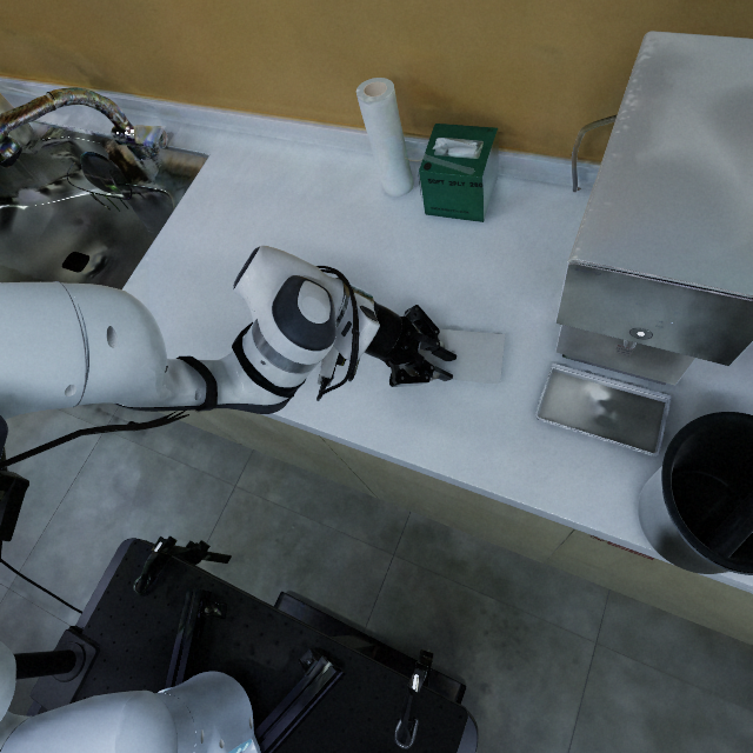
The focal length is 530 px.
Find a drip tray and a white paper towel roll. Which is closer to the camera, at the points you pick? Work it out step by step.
Drip tray: pixel (617, 419), depth ≈ 79.5 cm
White paper towel roll: pixel (372, 95), depth ≈ 91.8 cm
Compare the depths: 79.5 < 91.8
Answer: drip tray
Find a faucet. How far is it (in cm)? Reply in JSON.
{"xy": [139, 139], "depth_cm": 115.4}
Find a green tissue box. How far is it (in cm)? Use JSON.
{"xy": [460, 190], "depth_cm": 94.4}
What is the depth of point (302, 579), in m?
1.64
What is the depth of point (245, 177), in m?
1.18
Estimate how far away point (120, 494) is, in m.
1.88
